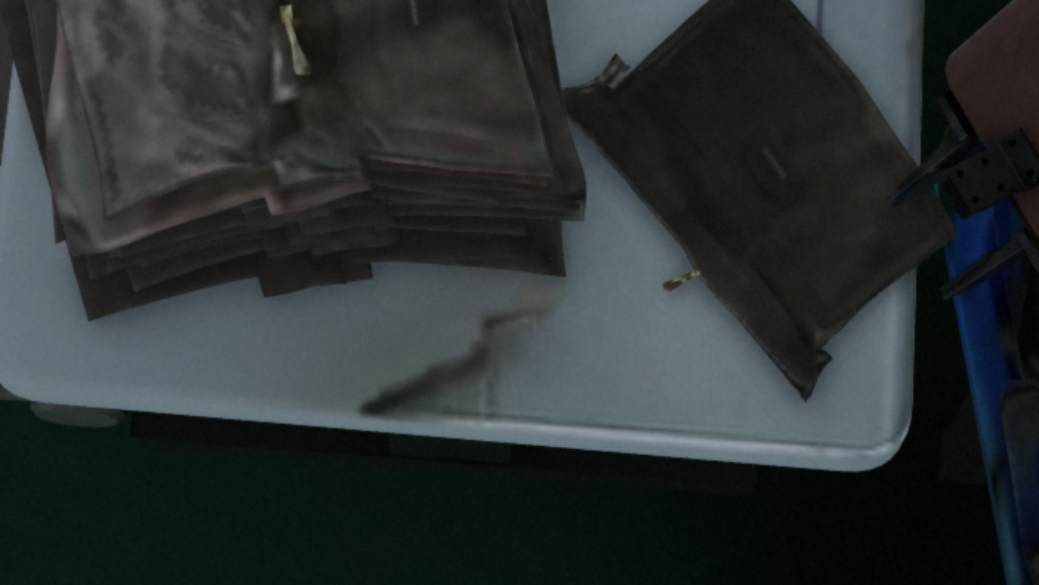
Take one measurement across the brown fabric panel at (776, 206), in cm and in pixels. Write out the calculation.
Actual span ≈ 19.1 cm
Opposite edges: (664, 41), (852, 318)
Span in the image = sqrt((852 - 664)^2 + (318 - 41)^2) = 335 px
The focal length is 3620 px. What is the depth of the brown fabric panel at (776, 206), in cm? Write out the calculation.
Depth = focal length * actual span / span in the image = 3620 * 19.1 / 335 = 206.4 cm
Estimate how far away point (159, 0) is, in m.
1.915
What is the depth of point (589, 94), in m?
2.056
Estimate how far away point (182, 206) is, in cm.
187.9
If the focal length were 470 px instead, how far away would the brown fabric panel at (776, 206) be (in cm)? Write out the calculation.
Depth = focal length * actual span / span in the image = 470 * 19.1 / 335 = 26.8 cm
